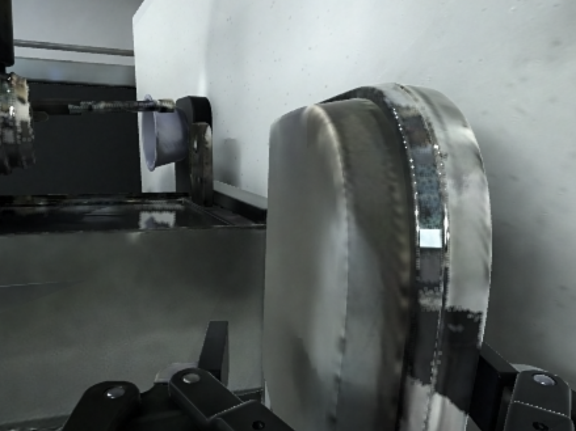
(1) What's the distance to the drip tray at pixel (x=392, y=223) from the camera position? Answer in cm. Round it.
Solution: 12 cm
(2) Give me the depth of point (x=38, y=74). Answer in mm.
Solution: 817 mm
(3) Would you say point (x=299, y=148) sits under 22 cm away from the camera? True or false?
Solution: true
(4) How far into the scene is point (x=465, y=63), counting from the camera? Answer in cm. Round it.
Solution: 20 cm
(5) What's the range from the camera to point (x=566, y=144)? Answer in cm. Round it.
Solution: 16 cm
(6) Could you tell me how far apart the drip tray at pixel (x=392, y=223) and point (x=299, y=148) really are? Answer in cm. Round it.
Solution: 6 cm
